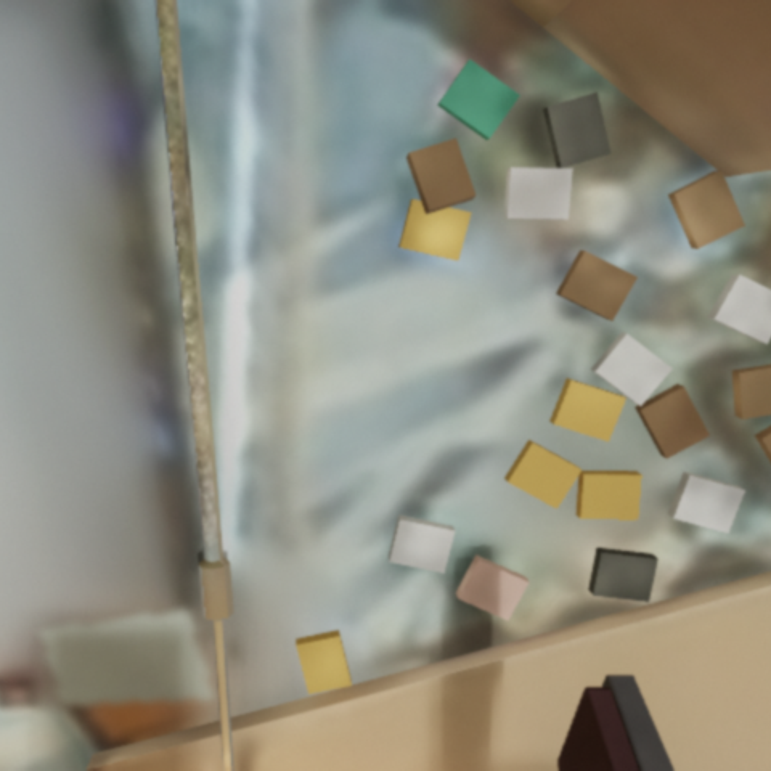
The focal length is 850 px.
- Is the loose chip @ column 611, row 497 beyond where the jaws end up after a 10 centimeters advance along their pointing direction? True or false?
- False
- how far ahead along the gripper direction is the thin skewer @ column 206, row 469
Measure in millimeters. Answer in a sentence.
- The thin skewer @ column 206, row 469 lies ahead of the gripper tips, along the gripper axis, by 50 millimeters.
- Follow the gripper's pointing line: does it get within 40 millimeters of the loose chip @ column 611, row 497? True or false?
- False
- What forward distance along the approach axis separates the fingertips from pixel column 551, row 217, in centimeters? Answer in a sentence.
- Along where the gripper points, the separation between its tips and pixel column 551, row 217 is 7.2 centimeters.
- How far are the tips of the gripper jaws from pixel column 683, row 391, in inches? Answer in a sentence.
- Measured at the fingertips, my distance to pixel column 683, row 391 is 3.9 inches.
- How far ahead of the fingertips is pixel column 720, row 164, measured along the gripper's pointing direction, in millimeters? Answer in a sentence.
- Moving straight along its axis, the tool tip reaches the level of pixel column 720, row 164 after 75 millimeters.
